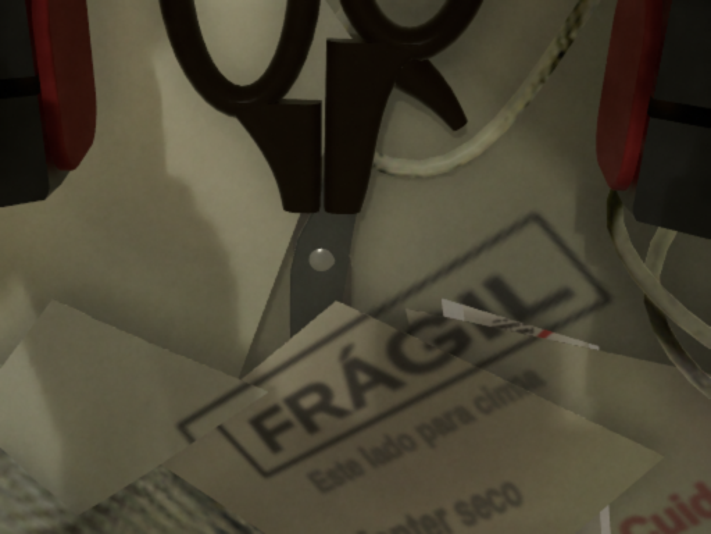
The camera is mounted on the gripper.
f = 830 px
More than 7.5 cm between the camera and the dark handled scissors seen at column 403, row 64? Yes
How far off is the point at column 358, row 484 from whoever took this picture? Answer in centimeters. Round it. 22 cm
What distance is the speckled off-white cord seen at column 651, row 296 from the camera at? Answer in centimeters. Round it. 19 cm
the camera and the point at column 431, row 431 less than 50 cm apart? Yes
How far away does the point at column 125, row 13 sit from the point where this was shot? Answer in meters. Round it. 0.17 m
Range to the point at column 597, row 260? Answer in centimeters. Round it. 20 cm
